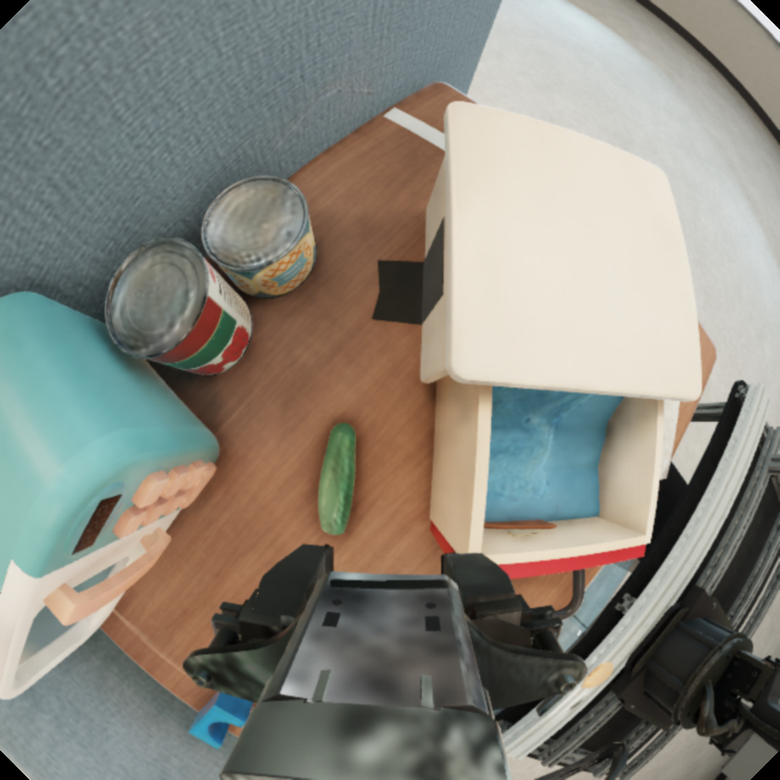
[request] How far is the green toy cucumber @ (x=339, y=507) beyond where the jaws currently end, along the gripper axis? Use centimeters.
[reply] Counting only the direction the gripper points, the green toy cucumber @ (x=339, y=507) is ahead of the jaw tips by 8.4 cm.
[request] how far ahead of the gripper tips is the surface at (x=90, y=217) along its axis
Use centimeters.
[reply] The gripper's remaining advance to be level with the surface at (x=90, y=217) is 0.6 cm.
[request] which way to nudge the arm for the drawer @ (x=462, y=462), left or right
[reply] To reach the drawer @ (x=462, y=462), the hand has to go right.
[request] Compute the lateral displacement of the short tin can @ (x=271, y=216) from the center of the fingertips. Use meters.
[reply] Compared with the fingertips, the short tin can @ (x=271, y=216) sits off to the side by 0.067 m left.
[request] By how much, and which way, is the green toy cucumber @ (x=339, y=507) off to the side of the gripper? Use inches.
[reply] Seen from the wrist camera, the green toy cucumber @ (x=339, y=507) is offset from the fingertips by 1.2 in left.
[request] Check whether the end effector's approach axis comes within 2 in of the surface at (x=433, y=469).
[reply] Yes
